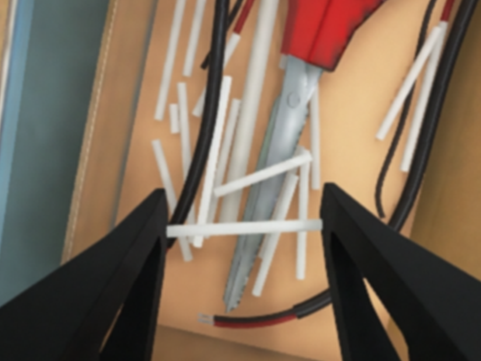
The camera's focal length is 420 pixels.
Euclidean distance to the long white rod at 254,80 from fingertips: 5 centimeters
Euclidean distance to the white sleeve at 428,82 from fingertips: 9 centimeters
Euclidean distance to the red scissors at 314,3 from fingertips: 8 centimeters
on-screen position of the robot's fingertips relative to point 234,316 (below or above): above
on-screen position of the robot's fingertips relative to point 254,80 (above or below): below
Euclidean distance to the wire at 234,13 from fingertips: 8 centimeters
